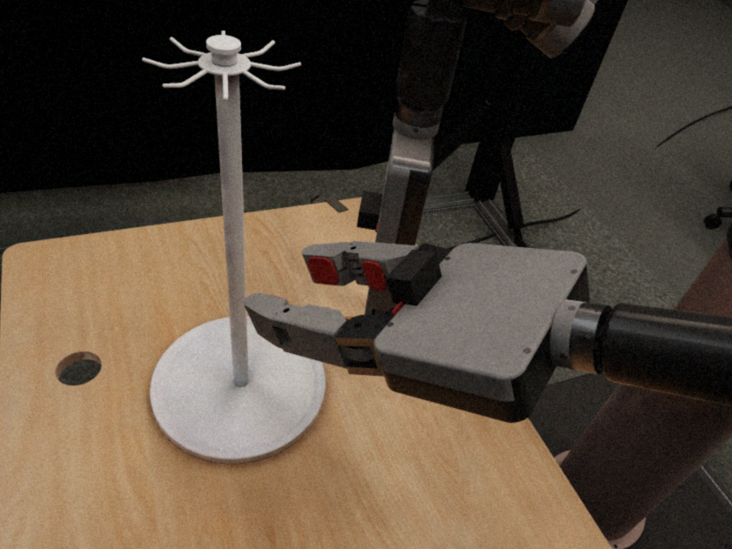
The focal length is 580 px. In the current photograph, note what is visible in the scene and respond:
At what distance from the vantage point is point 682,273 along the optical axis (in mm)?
1974

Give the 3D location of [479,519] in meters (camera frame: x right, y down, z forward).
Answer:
(0.126, 0.272, 0.644)

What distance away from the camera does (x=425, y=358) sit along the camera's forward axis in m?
0.384

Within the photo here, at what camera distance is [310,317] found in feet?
1.541

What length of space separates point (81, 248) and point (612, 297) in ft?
5.089

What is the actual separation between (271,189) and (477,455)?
1.484m

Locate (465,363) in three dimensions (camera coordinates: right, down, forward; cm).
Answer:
(6.3, 5.6, 37.0)

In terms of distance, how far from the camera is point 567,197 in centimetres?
221.2

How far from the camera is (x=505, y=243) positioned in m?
1.944

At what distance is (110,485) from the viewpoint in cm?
62.3

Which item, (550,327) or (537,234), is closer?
(550,327)

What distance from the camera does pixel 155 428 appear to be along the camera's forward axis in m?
0.676

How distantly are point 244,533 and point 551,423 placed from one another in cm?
76.9

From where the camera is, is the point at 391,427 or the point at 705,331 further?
the point at 391,427

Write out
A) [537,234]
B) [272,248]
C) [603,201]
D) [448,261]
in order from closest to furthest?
[448,261], [272,248], [537,234], [603,201]

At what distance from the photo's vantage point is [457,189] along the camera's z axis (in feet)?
7.086

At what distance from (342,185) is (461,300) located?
1.696 m
